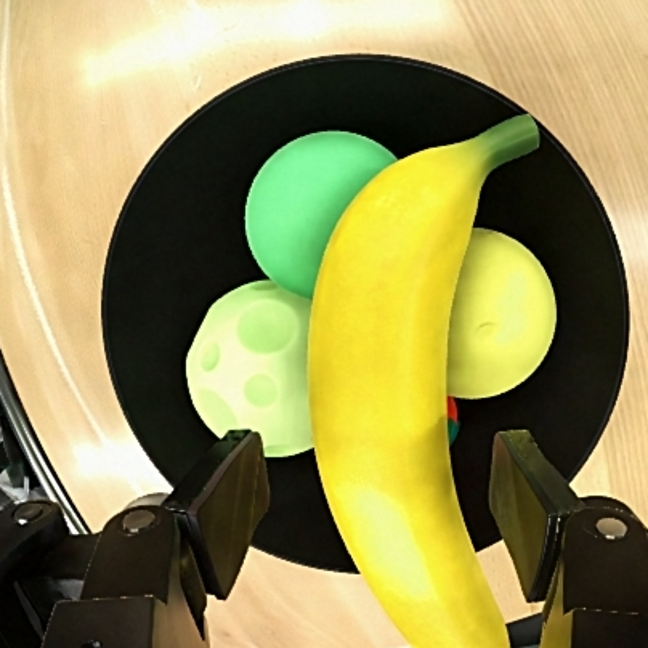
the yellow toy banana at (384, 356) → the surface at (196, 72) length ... 174 millimeters
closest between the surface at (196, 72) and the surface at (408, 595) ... the surface at (408, 595)
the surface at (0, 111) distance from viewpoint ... 201 millimeters
